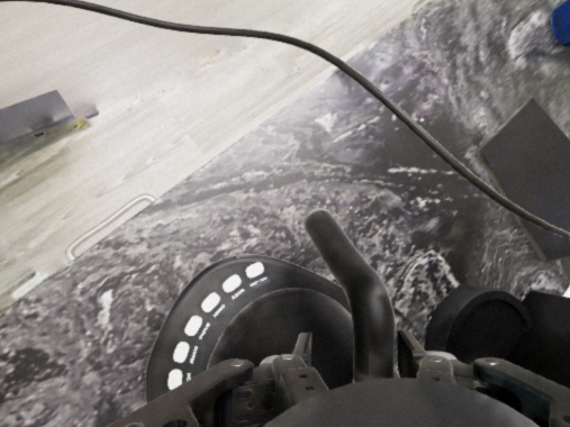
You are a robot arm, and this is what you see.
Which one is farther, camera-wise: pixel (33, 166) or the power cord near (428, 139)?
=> pixel (33, 166)
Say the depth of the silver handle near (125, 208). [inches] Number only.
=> 17.2
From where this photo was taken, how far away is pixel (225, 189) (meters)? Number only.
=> 0.335
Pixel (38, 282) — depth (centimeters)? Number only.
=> 111.2
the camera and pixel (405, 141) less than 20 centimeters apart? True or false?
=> False.
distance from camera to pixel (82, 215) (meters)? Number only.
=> 1.141
